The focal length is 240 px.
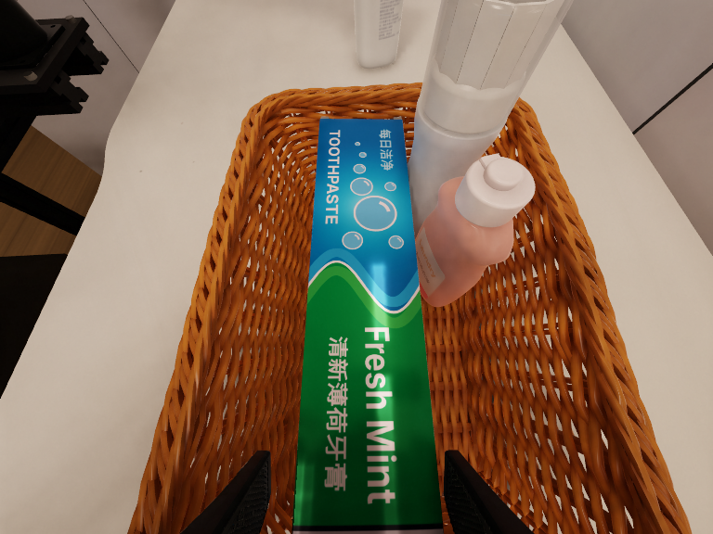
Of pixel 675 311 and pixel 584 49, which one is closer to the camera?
pixel 675 311

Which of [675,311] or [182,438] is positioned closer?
[182,438]

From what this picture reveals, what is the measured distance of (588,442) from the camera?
102mm

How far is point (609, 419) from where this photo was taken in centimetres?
9.6

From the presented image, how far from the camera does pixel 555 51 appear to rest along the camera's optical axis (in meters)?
0.327

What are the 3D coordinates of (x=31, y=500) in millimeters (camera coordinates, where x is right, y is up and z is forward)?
(-212, -152, 157)

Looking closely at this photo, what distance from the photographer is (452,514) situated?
0.303 ft

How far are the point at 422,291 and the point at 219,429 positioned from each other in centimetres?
13.9

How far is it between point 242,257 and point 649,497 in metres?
0.194

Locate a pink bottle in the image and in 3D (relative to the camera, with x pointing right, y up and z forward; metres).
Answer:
[445,259], at (0.048, 0.004, 0.130)

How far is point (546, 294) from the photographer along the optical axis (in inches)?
5.00

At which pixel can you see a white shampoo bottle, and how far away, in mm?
(382,47), 302 mm

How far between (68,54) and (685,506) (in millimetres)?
664

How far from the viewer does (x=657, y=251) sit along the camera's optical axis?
21.3cm

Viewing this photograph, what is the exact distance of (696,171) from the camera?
22.6cm

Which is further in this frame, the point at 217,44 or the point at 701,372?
the point at 217,44

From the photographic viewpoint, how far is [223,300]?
0.395ft

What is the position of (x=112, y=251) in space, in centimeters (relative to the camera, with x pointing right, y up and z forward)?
(-22.9, 1.4, 22.6)

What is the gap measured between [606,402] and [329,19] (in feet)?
1.764
